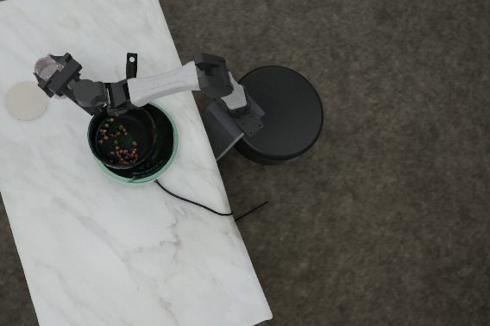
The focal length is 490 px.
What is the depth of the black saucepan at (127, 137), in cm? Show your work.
Real span ≈ 19.5 cm
Edges: (87, 135), (156, 139)
Span in pixels = sqrt((156 - 87)^2 + (139 - 135)^2) = 69 px
Distance from the camera = focal length * real span / span in pixels = 490 * 19.5 / 69 = 138.5 cm
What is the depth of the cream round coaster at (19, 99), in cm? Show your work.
Real span ≈ 12.6 cm
Edges: (12, 86), (38, 116)
Span in pixels = sqrt((38 - 12)^2 + (116 - 86)^2) = 40 px
Distance from the camera = focal length * real span / span in pixels = 490 * 12.6 / 40 = 154.3 cm
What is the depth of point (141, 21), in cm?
165.7
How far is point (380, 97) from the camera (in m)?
2.57
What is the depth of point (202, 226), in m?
1.52
